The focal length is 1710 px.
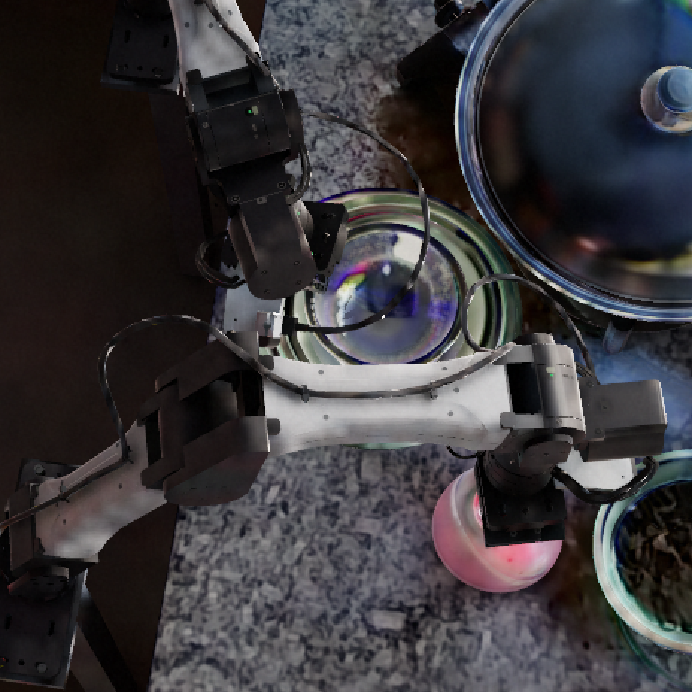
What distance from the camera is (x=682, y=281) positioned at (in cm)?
147.3

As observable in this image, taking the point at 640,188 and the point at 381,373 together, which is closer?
the point at 381,373

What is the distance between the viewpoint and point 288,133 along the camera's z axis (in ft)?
4.33

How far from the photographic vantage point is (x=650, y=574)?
1.55 m

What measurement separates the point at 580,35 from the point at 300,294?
34.5 cm

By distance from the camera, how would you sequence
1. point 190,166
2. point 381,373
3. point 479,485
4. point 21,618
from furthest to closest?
point 190,166, point 21,618, point 479,485, point 381,373

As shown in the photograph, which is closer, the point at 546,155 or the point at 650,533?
the point at 546,155

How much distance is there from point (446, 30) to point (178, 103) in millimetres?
397

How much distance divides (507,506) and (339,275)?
0.30m

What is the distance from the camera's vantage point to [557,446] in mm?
1254

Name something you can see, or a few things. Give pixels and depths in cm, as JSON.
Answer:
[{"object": "green bowl", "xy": [673, 466], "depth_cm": 157.5}]

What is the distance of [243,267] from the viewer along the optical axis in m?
1.35

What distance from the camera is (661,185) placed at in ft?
4.78

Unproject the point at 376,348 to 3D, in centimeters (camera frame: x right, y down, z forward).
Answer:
(2.8, 0.2, 156.4)

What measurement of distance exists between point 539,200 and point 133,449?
42.7cm

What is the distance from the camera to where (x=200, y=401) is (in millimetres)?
1243

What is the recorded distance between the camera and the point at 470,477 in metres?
1.56

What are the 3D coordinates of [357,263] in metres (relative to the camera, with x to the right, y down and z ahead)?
(0.010, -0.076, 1.582)
